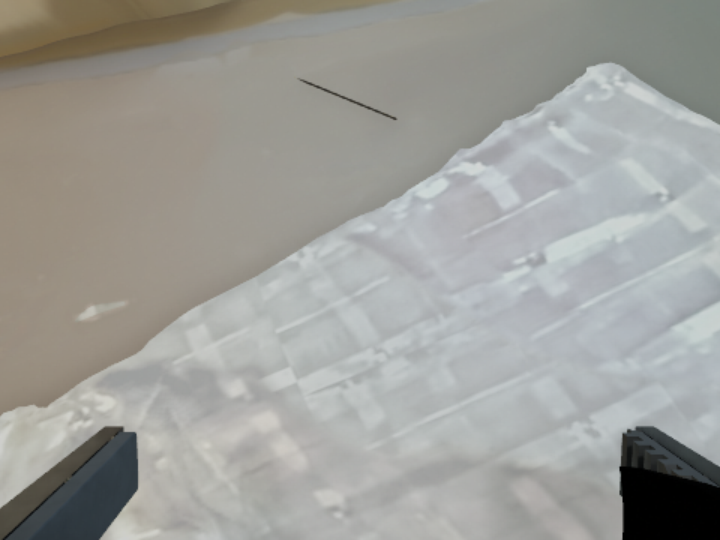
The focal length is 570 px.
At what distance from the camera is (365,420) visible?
0.175 metres

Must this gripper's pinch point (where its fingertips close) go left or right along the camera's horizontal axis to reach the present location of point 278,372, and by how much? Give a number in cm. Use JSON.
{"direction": "left", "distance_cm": 3.0}

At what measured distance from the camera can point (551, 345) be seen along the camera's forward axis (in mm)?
186

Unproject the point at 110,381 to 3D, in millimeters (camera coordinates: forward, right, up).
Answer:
(179, -80, -36)

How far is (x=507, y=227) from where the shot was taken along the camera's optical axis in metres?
0.206

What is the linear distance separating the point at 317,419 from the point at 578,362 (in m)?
0.085

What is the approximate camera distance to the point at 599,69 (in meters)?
0.240

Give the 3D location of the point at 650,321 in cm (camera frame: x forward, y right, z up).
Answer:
(19.0, 9.6, -1.7)

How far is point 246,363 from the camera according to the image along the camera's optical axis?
0.182 metres

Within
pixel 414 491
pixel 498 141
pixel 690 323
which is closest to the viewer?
pixel 414 491

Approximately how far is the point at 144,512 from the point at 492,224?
14.7 cm

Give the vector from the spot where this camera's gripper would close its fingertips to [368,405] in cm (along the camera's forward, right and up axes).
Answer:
(6.8, -0.1, -0.6)

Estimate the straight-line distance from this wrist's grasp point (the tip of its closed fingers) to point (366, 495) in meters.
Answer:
0.064

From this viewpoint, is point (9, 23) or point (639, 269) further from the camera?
point (9, 23)

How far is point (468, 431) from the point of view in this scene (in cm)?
17.4

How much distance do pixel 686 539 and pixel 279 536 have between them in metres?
0.164

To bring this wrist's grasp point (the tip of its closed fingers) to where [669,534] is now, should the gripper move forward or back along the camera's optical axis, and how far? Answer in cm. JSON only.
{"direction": "back", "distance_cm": 9.4}

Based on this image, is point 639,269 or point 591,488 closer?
point 591,488

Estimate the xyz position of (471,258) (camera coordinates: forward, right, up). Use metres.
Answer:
(0.200, 0.039, 0.004)

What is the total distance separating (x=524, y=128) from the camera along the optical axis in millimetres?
227

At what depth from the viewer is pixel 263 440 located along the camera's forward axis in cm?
17.2

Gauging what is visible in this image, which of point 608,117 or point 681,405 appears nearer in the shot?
point 681,405

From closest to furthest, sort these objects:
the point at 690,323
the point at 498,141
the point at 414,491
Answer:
the point at 414,491, the point at 690,323, the point at 498,141

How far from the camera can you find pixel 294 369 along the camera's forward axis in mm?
182

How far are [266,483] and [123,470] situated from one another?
7.3 cm

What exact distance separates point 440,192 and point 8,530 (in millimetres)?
172

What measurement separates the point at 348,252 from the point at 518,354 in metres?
0.066
